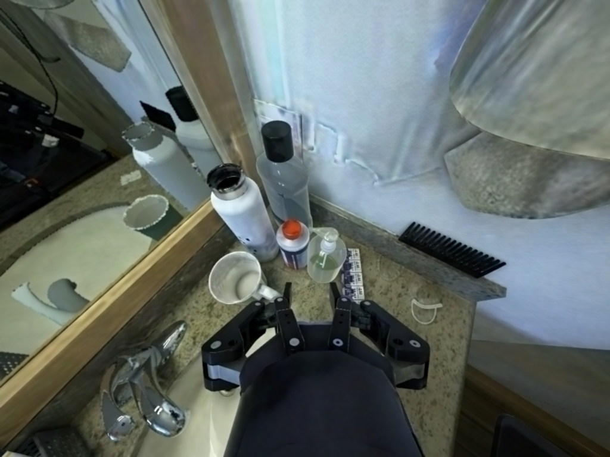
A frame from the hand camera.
the black comb @ (425, 249) range from camera: 35.2 centimeters.
the white tall bottle @ (248, 204) depth (from camera): 25.2 centimeters.
the white tall bottle @ (248, 204) distance from the mug @ (240, 285): 23.2 centimeters.
the faucet @ (152, 360) camera depth: 31.2 centimeters.
